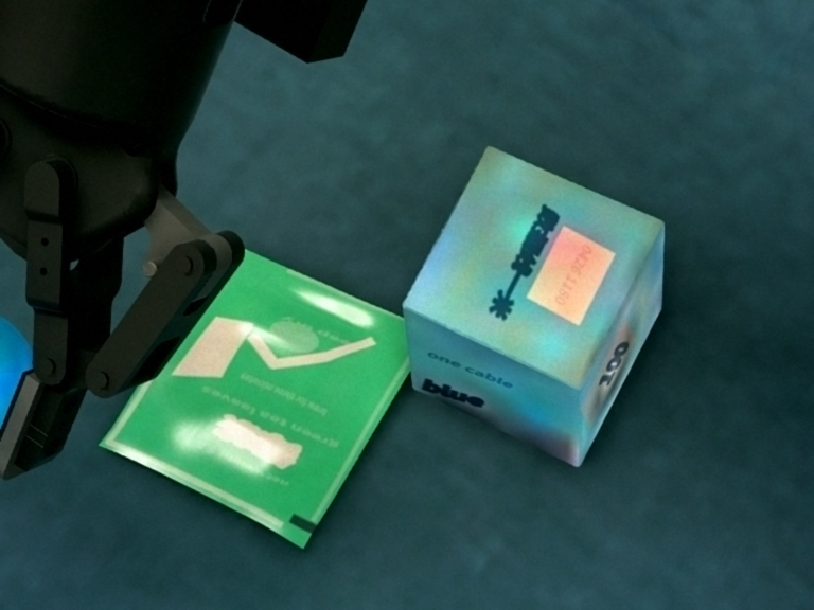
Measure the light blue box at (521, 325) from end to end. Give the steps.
Actual span ≈ 9.9 cm
Edge pixels: (477, 419), (588, 188)
Span in pixels = √((588 − 477)² + (419 − 188)²) = 256 px
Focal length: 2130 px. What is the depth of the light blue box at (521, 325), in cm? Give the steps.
Distance from the camera = focal length × actual span ÷ span in pixels = 2130 × 9.9 ÷ 256 = 82.4 cm
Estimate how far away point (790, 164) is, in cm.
86.1
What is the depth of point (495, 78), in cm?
88.4
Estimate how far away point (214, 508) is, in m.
0.81
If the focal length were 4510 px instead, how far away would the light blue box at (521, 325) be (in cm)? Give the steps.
Distance from the camera = focal length × actual span ÷ span in pixels = 4510 × 9.9 ÷ 256 = 174.4 cm
